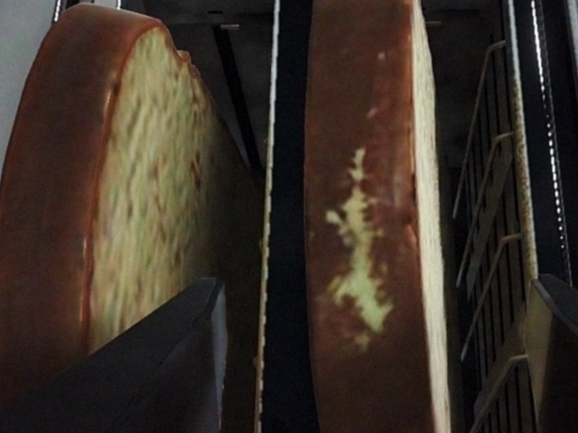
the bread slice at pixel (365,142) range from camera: 138 mm
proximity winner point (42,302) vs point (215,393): Point (215,393)
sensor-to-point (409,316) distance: 131 mm
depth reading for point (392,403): 133 mm
